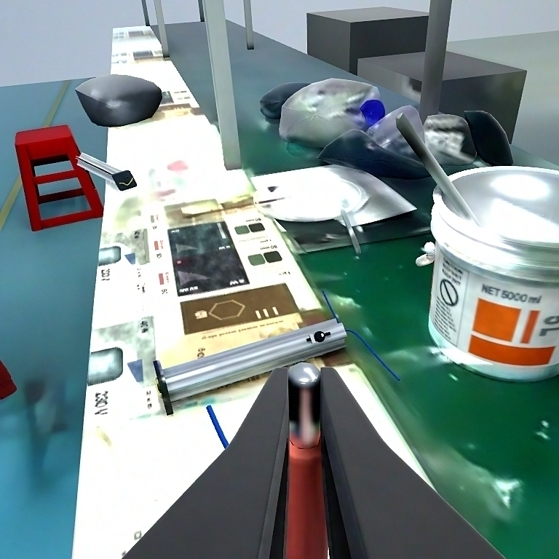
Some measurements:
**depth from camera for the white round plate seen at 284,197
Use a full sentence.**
The z-distance from the camera to the white round plate seen at 284,197 is 107.8cm.

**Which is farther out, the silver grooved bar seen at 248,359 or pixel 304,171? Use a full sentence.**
Comparing the silver grooved bar seen at 248,359 with pixel 304,171, the object at greater depth is pixel 304,171.

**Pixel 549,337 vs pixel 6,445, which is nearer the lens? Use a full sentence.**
Measured from the camera, the closer of pixel 549,337 and pixel 6,445 is pixel 549,337.

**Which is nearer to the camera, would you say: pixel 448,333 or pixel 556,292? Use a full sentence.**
Between pixel 448,333 and pixel 556,292, the one more in the foreground is pixel 556,292.

